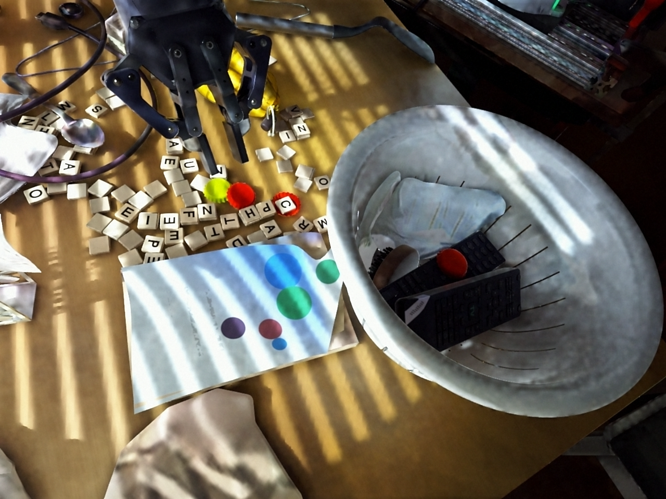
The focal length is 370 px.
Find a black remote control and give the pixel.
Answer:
(483, 304)

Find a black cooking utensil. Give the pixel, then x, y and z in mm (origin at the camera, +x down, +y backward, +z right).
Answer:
(289, 25), at (-359, -597, -69)

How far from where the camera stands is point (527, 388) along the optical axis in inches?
9.02

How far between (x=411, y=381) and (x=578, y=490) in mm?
1077

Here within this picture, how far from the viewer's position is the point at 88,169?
1.398ft

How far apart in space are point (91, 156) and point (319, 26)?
40.3 centimetres

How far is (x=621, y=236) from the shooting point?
1.017 feet

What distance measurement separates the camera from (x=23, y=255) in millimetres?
366

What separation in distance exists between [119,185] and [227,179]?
0.118 meters

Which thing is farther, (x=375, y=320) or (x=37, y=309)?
(x=37, y=309)

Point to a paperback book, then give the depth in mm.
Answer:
(227, 327), 342 mm

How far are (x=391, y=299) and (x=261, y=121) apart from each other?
1.050ft

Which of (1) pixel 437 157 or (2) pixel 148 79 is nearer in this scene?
(1) pixel 437 157

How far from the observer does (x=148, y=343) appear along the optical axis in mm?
323

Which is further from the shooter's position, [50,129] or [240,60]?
[240,60]

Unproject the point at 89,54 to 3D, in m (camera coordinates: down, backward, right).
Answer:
(-0.267, -0.512, -0.334)

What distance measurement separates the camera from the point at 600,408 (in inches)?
15.73

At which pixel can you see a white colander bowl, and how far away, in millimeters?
(539, 376), 282 millimeters

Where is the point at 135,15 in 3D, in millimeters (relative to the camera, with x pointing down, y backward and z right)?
(-156, -249, -132)

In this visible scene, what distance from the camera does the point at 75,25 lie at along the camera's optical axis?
53.5 centimetres

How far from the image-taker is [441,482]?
337 mm
